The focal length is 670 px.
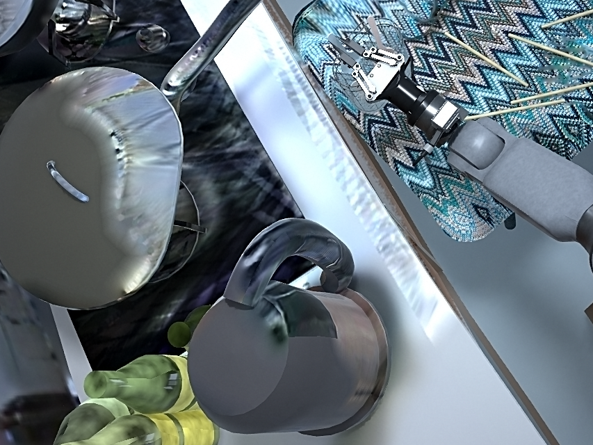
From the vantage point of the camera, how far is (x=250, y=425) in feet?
2.248

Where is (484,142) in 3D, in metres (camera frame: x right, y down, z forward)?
(0.289, -0.124, 1.041)

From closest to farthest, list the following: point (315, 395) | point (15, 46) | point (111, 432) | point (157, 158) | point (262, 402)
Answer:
point (262, 402) → point (315, 395) → point (111, 432) → point (157, 158) → point (15, 46)

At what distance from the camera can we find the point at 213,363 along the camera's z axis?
2.233 ft

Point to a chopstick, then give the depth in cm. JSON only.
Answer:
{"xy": [543, 103], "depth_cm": 125.3}

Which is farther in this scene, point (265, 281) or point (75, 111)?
point (75, 111)

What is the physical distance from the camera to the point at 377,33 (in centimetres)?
126.0

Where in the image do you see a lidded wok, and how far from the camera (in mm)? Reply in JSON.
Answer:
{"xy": [99, 149], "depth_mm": 859}

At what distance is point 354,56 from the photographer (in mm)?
1241

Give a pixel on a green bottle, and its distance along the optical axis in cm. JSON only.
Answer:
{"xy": [151, 380], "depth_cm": 79.3}

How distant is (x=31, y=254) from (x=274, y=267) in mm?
380

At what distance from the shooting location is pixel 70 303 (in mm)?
880

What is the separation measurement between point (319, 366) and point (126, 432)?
253 millimetres

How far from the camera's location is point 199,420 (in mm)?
927

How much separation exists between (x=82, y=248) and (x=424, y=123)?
56.1cm

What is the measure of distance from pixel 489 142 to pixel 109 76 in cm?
57.0

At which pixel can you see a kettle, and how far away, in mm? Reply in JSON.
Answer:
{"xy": [251, 354], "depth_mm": 670}

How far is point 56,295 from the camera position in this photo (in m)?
0.885

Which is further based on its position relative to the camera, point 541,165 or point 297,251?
point 541,165

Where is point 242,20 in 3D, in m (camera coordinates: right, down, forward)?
(-0.070, -0.261, 0.873)

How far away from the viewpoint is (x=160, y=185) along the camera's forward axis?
846mm
